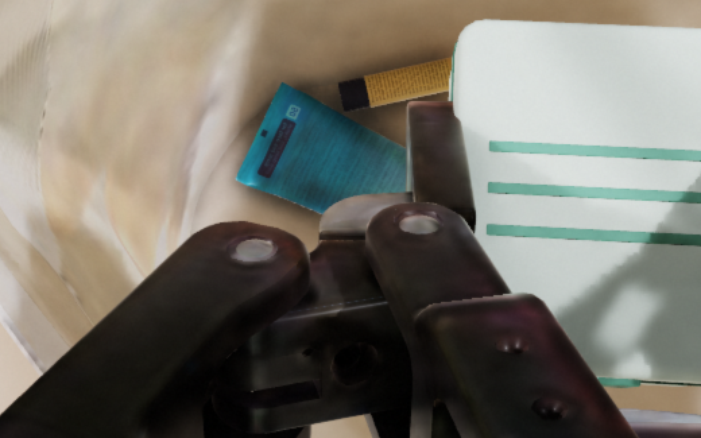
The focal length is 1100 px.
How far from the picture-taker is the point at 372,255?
121 millimetres

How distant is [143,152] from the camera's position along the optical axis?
0.478 m

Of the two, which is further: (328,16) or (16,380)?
(16,380)

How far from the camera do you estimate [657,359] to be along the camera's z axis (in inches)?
5.91

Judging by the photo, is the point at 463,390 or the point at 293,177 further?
the point at 293,177

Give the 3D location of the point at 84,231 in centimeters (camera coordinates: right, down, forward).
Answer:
(-8.9, 0.4, 36.5)

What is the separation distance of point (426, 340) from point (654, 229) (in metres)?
0.063

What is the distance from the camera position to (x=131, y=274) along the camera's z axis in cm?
37.8

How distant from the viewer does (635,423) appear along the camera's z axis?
0.097m

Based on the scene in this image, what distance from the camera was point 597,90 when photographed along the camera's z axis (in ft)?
0.515

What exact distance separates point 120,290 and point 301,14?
19.2 cm

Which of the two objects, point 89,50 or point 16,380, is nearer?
point 89,50

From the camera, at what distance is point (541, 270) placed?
153 millimetres

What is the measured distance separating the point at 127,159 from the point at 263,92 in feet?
0.341

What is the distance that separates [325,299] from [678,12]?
44.0 cm

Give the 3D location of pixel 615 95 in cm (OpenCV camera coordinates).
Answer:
(3.8, -1.8, 15.7)

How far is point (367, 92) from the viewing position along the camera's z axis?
532mm
